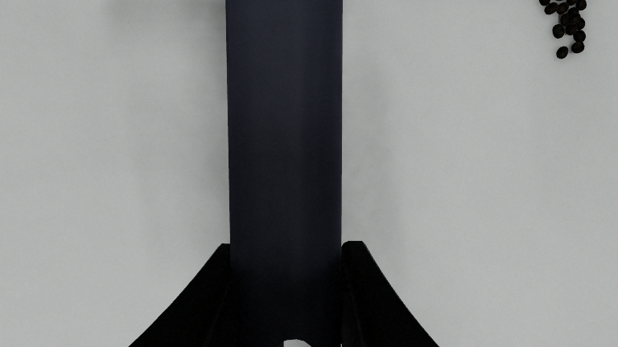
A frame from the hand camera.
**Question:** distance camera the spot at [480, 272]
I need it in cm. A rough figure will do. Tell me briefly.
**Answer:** Depth: 29 centimeters.

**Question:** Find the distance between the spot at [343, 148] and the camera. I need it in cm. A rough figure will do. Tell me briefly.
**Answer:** Around 28 centimeters.

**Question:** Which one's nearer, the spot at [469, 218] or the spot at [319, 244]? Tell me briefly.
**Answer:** The spot at [319, 244], it seems.

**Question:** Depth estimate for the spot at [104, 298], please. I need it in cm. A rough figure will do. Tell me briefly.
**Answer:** The depth is 26 centimeters.

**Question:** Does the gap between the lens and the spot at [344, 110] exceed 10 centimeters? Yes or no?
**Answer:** Yes

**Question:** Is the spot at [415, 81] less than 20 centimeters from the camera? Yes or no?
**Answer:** No

